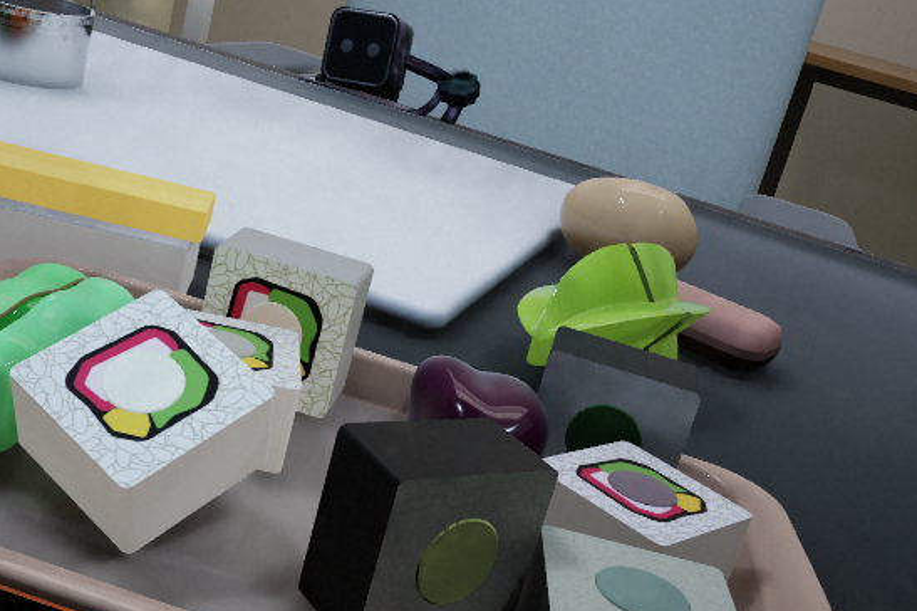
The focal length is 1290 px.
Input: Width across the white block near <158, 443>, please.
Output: around 43 millimetres
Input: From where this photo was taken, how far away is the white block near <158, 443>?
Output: around 239 millimetres
